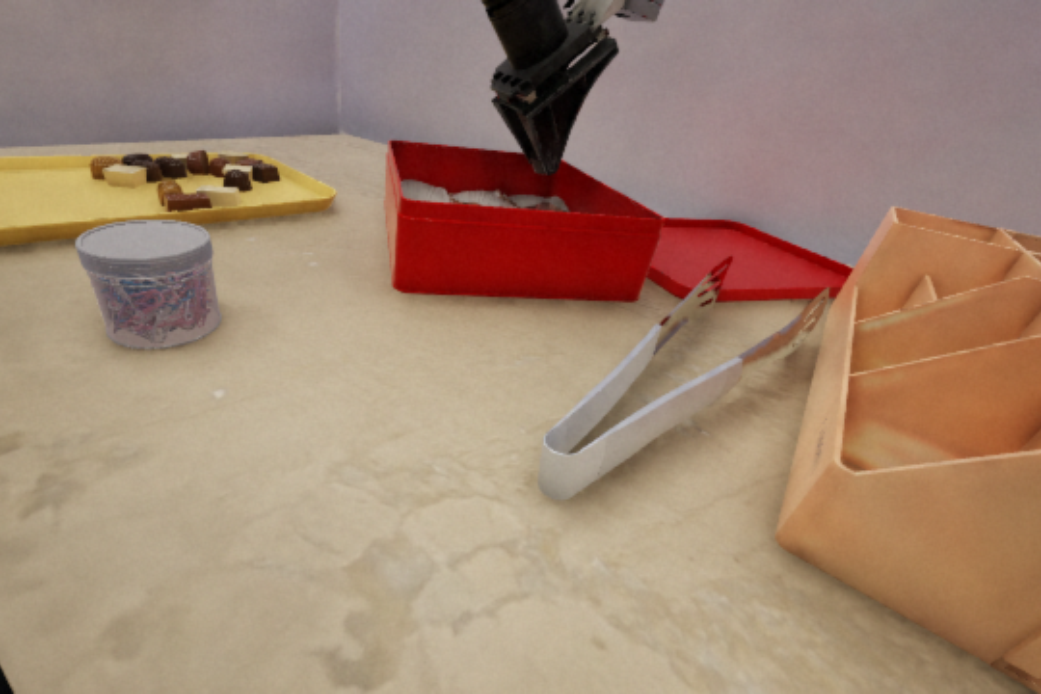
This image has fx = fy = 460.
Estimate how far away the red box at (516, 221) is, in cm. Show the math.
True size ~ 20.0 cm
Edge pixels: (385, 216), (660, 227)
Size in the image = sqrt((660 - 385)**2 + (227 - 216)**2) = 275 px
Distance from the camera = focal length * true size / size in the image = 460 * 20.0 / 275 = 33.5 cm
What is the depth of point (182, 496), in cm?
16.8
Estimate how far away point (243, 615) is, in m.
0.136
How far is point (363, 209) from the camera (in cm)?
49.7
